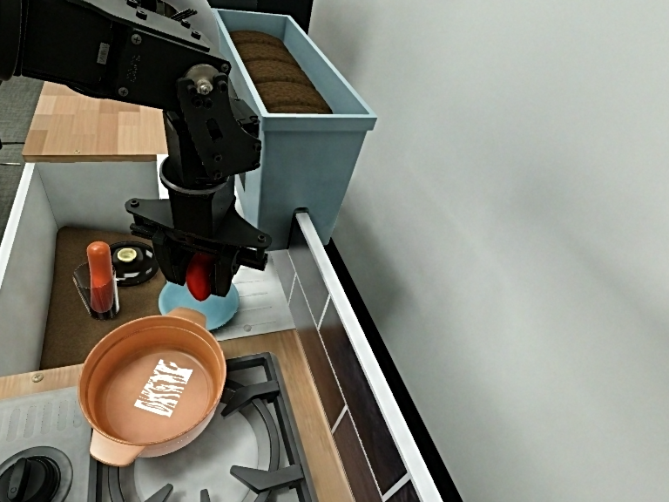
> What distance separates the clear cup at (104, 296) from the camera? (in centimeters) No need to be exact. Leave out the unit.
46
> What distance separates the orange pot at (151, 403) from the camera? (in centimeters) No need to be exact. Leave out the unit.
27
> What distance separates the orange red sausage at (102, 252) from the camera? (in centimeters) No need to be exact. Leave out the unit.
43
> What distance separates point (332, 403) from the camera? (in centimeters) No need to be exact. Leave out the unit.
32
